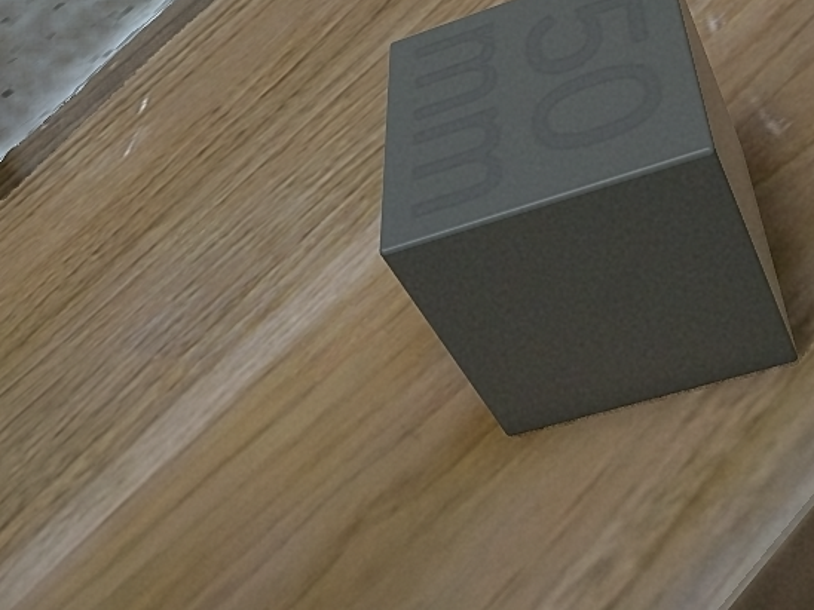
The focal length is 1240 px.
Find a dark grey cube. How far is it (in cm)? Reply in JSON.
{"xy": [541, 155], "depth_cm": 18.6}
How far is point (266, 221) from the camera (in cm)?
28.8
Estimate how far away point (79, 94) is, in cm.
36.7
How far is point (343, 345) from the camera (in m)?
0.25
